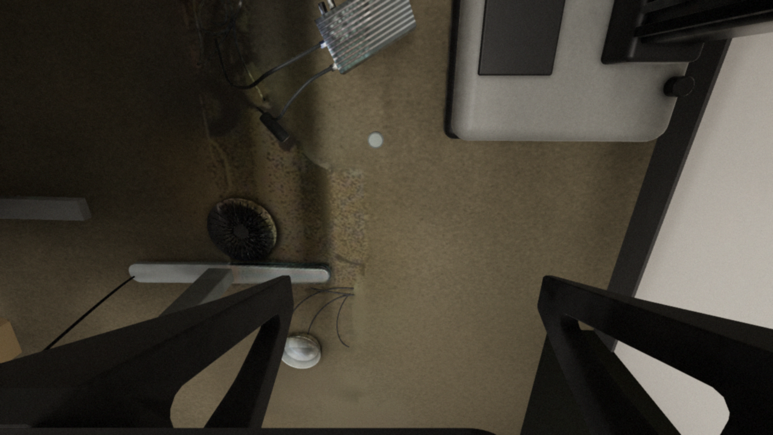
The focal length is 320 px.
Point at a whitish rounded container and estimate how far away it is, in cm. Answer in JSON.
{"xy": [299, 346], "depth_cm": 120.1}
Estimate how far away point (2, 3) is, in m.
0.804
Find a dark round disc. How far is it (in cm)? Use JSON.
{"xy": [249, 222], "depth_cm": 99.3}
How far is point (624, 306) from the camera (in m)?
0.076
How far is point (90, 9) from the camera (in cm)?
80.2
